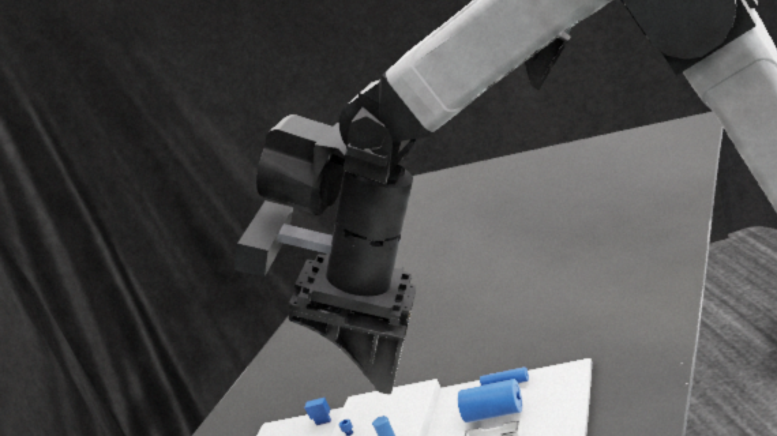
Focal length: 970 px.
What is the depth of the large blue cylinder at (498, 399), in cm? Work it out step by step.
Real size: about 6.4 cm
Edge pixels: (458, 407), (521, 395)
Size in pixels = sqrt((521 - 458)^2 + (407 - 395)^2) = 64 px
Depth = focal length * real size / size in pixels = 970 * 6.4 / 64 = 97.0 cm
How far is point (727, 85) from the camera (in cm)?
67.1
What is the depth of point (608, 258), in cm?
121.7
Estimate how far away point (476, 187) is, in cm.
160.0
